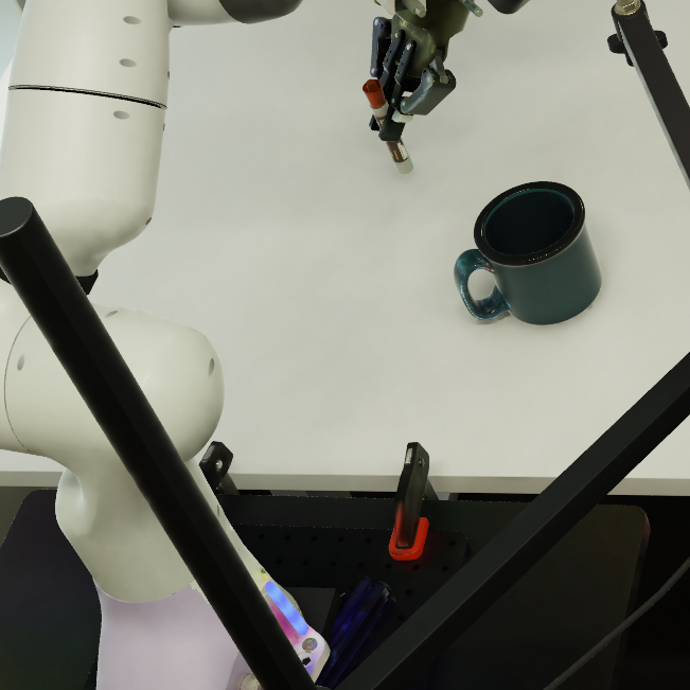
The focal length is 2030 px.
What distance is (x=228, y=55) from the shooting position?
7.630 feet

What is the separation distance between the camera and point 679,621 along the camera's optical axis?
2.625 m

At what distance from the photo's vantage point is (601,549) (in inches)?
65.17

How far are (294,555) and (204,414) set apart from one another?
1.345 ft

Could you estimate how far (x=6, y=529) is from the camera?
253.2cm

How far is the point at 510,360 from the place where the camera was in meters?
1.853

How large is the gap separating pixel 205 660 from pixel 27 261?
2.354 feet

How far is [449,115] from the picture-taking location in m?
2.122

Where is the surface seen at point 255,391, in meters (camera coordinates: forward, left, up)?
(1.935, 0.085, -0.044)

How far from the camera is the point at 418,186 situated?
2061mm

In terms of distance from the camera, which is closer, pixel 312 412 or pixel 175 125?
pixel 312 412

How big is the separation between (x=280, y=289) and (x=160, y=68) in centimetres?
64.1

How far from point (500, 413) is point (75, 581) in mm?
408

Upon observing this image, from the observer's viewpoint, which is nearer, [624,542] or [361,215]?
[624,542]

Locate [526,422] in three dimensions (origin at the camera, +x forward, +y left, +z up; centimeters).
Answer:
(179.5, -16.0, -6.8)

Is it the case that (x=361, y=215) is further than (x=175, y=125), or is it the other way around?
(x=175, y=125)

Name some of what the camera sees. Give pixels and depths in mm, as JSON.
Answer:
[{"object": "dark blue mug", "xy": [538, 260], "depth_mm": 1798}]

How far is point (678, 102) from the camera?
1.350m
